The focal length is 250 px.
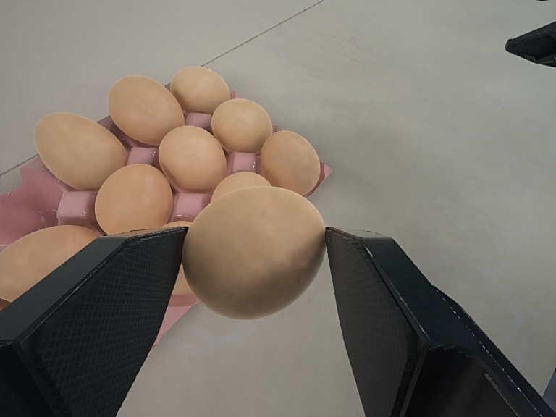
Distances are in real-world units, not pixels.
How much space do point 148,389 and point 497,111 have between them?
41.1 centimetres

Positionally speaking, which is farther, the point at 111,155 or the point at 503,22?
the point at 503,22

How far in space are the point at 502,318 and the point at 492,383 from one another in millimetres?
234

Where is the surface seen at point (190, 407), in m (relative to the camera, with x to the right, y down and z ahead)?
(-0.054, 0.124, 0.155)

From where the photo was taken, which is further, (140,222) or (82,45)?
(82,45)

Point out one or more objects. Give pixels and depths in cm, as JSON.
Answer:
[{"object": "egg", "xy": [239, 257], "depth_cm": 6.2}]

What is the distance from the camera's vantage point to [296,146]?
0.537 ft

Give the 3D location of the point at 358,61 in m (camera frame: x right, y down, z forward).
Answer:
(0.093, -0.169, 0.286)

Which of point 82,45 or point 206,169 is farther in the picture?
point 82,45

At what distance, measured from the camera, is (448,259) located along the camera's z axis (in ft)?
0.68

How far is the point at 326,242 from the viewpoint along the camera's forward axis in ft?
0.26

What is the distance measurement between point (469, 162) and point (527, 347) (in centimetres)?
16.1

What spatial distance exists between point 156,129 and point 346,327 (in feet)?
0.54

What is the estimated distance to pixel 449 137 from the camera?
25.6 centimetres

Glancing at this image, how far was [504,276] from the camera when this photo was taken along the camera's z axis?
0.673 feet

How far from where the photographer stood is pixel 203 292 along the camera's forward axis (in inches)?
2.61

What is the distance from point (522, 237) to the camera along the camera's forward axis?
0.22 metres

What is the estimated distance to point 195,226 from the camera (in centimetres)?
7.0
